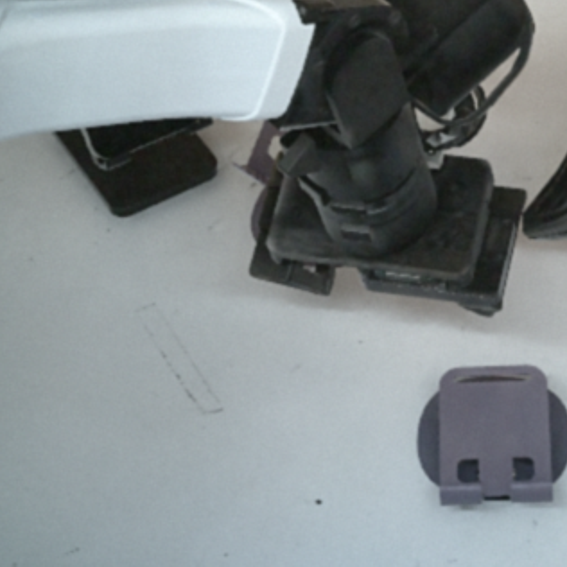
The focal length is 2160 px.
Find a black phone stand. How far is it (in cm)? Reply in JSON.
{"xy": [135, 189], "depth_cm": 127.8}
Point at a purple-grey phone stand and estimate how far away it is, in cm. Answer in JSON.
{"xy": [496, 449], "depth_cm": 113.2}
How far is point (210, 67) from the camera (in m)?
0.850
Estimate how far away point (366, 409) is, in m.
1.179
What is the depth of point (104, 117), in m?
0.823
